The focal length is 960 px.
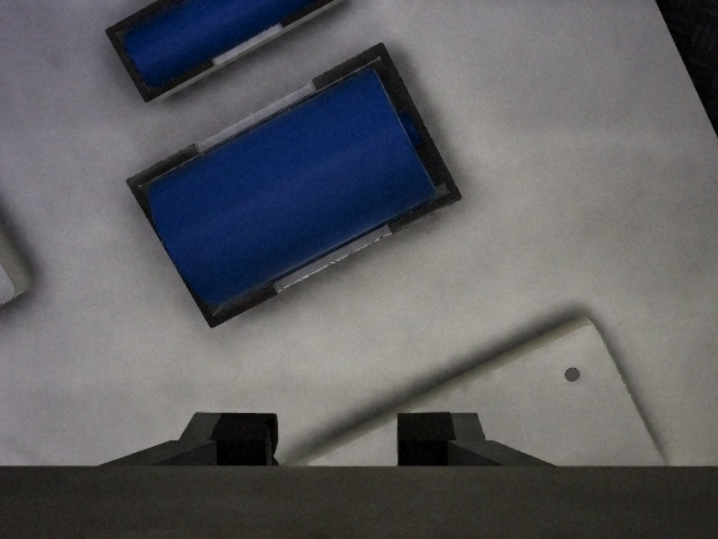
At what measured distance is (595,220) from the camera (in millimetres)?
238

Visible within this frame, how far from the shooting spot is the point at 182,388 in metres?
0.25

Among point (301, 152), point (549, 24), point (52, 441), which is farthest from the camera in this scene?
point (52, 441)

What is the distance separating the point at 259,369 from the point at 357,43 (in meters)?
0.09

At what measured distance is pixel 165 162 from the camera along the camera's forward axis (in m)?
0.22

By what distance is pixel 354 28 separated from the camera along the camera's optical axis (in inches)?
9.10

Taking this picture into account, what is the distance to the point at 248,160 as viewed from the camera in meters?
0.21

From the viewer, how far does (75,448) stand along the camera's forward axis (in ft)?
0.83

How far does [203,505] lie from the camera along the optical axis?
111 millimetres

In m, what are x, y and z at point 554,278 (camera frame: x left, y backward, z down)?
(-0.049, -0.241, 0.002)

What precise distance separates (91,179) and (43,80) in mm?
26

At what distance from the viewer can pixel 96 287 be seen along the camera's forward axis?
24.6 cm

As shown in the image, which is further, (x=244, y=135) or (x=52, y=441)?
(x=52, y=441)

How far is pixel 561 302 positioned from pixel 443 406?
4.0 cm

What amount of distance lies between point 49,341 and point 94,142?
53 millimetres

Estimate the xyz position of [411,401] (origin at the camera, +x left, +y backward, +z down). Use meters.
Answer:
(-0.014, -0.248, 0.034)

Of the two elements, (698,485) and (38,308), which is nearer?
(698,485)
